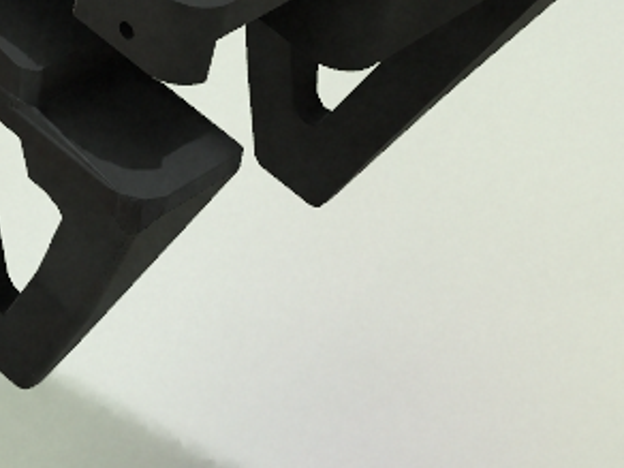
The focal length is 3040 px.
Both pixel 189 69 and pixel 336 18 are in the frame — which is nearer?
pixel 189 69

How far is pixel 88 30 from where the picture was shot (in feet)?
1.29

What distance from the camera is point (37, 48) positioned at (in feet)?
1.28

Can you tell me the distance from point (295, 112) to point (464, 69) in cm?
3.8

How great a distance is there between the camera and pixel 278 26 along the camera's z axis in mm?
408

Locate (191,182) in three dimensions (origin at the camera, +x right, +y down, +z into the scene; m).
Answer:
(-0.015, -0.007, 0.387)

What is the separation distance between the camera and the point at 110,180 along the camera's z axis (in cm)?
38.4

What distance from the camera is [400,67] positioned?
469 mm

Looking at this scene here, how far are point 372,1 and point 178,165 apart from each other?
0.04m

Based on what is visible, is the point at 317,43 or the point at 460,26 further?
the point at 460,26

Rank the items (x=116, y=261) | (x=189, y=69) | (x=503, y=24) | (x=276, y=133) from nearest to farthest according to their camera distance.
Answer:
(x=189, y=69), (x=116, y=261), (x=503, y=24), (x=276, y=133)

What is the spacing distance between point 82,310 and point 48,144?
0.04 meters

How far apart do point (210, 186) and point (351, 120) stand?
0.298 feet

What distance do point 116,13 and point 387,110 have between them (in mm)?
107

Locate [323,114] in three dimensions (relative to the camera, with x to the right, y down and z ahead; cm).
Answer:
(0.2, -1.9, 49.0)

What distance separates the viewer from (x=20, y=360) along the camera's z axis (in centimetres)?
44.7

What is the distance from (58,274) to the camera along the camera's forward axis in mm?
419

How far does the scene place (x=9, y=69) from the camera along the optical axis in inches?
15.25

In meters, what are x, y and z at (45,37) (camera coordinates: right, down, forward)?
(-0.034, -0.025, 0.391)

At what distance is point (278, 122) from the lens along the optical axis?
1.615 ft

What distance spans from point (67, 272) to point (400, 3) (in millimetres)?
59

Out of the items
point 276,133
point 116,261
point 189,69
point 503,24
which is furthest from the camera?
point 276,133
